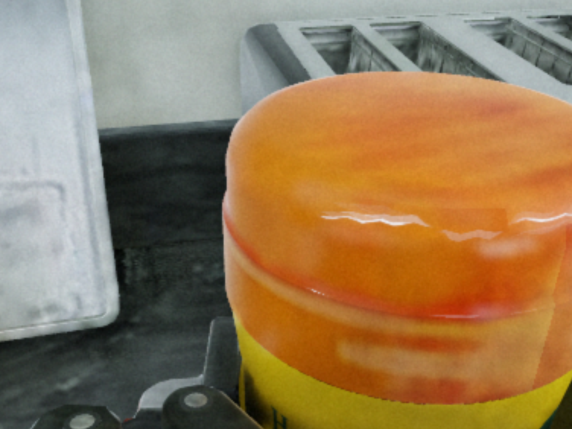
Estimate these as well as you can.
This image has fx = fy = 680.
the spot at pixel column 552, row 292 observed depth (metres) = 0.10
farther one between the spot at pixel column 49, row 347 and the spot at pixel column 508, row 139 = spot at pixel column 49, row 347
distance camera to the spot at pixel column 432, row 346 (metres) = 0.10
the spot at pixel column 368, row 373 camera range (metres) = 0.11
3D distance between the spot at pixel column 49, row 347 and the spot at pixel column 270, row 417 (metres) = 0.36
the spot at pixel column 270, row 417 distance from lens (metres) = 0.13
